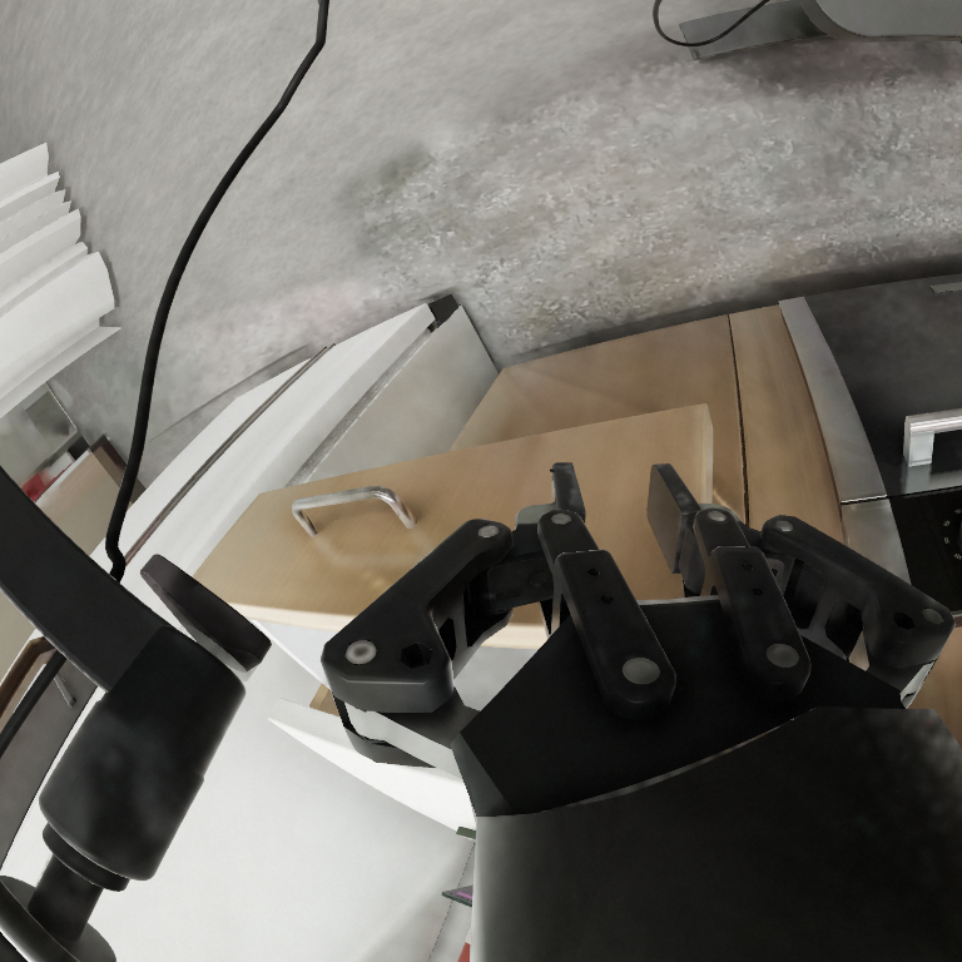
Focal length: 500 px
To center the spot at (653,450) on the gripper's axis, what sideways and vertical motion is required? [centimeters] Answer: Right: 4.0cm, down: 1.9cm.
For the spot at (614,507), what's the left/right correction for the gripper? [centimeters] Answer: Right: 1.5cm.
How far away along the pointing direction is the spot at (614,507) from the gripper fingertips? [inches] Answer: About 2.2in.
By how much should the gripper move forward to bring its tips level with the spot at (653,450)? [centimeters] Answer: About 8.7cm.
